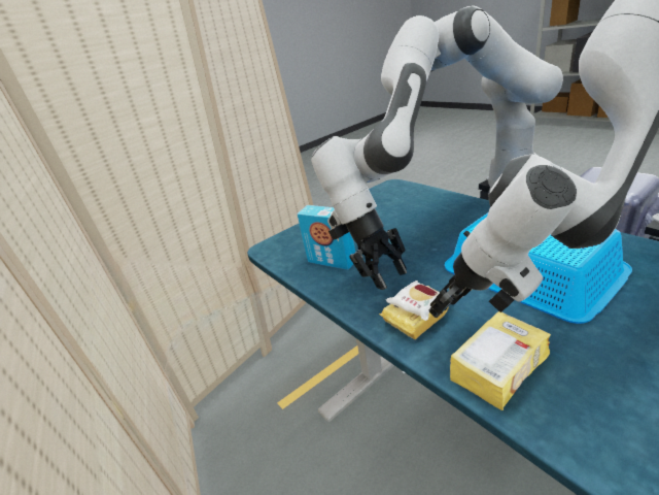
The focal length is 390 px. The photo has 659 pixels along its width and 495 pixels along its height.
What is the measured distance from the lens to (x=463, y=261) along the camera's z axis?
64.8cm

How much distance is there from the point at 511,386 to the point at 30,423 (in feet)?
2.354

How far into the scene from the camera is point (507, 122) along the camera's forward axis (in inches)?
46.73

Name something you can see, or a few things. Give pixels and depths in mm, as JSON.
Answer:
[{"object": "white snack packet", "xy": [416, 299], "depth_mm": 812}]

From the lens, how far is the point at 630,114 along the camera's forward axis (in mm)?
564

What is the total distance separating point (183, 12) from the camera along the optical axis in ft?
4.313

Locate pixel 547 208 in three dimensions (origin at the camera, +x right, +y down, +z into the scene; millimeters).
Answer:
(284, -50, 502)

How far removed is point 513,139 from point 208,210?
3.679 ft

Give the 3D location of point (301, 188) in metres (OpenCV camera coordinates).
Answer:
(-0.143, -0.299, 1.945)

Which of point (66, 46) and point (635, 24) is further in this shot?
point (66, 46)

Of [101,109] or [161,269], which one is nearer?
[101,109]

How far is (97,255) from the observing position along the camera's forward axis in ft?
3.939

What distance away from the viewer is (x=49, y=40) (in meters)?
1.028

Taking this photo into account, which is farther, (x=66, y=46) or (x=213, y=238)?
(x=213, y=238)

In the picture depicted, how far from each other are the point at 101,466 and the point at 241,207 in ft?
3.715

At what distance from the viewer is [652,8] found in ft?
1.742

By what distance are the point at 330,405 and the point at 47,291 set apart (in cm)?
114.9

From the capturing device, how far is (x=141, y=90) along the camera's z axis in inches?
49.16
